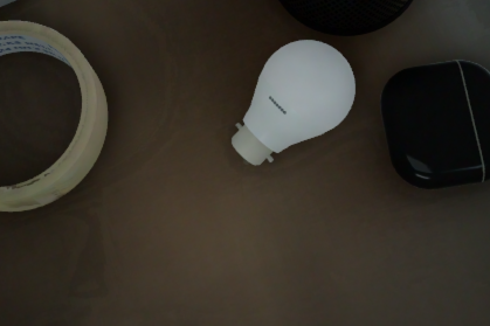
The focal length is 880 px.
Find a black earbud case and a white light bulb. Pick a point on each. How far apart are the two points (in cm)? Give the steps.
Black earbud case: at (468, 146), depth ≈ 40.8 cm
White light bulb: at (302, 91), depth ≈ 39.8 cm
Offset across the image ≈ 8.2 cm
Depth offset = 40.8 − 39.8 = 1.0 cm
Straight-line distance = √(offset across the image² + depth offset²) = √(8.2² + 1.0²) = 8.3 cm
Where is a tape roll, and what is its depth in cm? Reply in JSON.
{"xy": [73, 170], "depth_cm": 41.9}
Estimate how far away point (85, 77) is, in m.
0.43
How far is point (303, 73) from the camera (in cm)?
39.8
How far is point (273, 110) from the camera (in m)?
0.41
